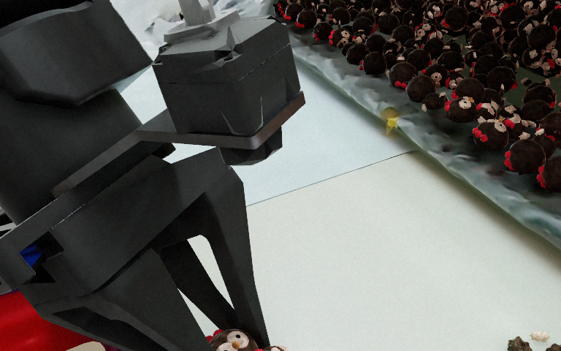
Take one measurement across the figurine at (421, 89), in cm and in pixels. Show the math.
Actual size: about 3.3 cm
Edges: (411, 79), (439, 108)
Apparent size = sqrt((439 - 411)^2 + (108 - 79)^2) = 40 px
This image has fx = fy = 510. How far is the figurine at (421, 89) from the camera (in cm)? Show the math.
Depth = focal length * actual size / apparent size = 510 * 3.3 / 40 = 42.1 cm
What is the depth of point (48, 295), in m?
0.18
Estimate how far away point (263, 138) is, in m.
0.12
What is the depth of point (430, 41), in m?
0.48
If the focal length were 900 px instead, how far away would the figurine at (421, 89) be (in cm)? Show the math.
Depth = focal length * actual size / apparent size = 900 * 3.3 / 40 = 74.2 cm
